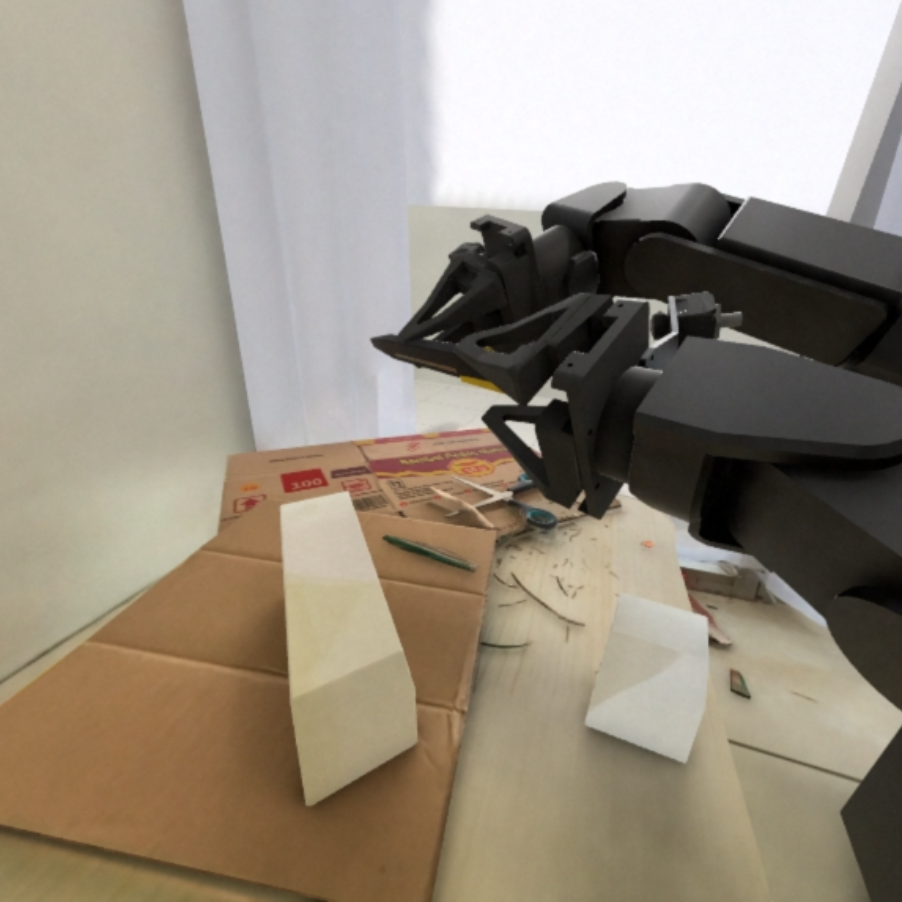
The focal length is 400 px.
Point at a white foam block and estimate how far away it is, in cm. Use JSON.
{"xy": [326, 638], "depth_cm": 18.2}
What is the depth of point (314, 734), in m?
0.17
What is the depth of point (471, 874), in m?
0.17
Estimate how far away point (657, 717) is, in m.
0.22
